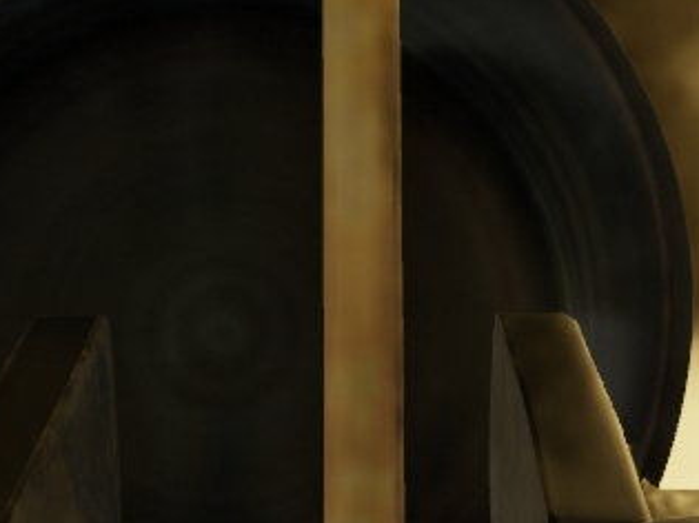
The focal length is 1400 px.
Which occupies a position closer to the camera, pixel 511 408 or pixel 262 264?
pixel 511 408

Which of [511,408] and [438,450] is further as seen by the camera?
[438,450]

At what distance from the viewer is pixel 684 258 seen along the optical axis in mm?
147

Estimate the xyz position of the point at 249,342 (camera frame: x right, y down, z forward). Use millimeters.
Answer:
(-14, 11, 192)

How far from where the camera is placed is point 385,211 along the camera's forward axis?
0.462ft

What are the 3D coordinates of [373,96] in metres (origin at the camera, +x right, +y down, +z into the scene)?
(0.002, -0.017, 0.142)

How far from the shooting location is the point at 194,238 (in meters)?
0.195

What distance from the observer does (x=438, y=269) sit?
19.4 centimetres

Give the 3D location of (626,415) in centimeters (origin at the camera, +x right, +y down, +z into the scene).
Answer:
(3.1, 1.7, 15.6)

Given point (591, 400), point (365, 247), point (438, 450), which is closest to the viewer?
point (591, 400)

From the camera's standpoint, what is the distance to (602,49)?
0.151 meters

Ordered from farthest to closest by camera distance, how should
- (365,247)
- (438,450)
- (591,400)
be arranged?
(438,450)
(365,247)
(591,400)

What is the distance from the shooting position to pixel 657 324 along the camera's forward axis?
151 millimetres

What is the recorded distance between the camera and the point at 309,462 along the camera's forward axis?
19.0cm

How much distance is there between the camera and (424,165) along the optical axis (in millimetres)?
196

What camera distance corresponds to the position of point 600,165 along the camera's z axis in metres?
0.165

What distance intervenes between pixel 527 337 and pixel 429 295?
8.1cm

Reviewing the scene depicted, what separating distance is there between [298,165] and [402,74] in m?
0.020

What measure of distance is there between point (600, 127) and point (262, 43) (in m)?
0.058

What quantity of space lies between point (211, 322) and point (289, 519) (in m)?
0.029

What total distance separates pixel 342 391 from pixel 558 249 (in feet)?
0.204

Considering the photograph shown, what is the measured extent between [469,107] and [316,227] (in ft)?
0.089

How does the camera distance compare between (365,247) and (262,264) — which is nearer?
(365,247)
